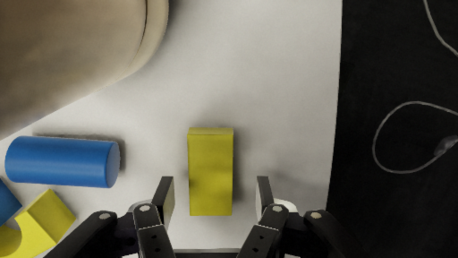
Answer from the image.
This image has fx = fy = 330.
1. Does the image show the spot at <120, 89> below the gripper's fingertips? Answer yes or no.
No.
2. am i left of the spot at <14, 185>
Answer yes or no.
no
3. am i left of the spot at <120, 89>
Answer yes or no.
no
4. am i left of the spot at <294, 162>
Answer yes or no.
yes
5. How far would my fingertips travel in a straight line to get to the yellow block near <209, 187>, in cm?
The yellow block near <209, 187> sits 0.7 cm from the gripper's fingertips.
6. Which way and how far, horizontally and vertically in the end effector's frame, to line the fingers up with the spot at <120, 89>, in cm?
The alignment correction needed for the spot at <120, 89> in the gripper frame is 6.2 cm left and 6.1 cm up.
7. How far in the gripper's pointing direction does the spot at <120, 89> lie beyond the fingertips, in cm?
Ignoring sideways offset, the spot at <120, 89> is ahead of the fingertips along the tool axis by 1.9 cm.
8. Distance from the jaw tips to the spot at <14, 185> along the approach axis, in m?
The approach depth from the fingertips to the spot at <14, 185> is about 0.019 m.
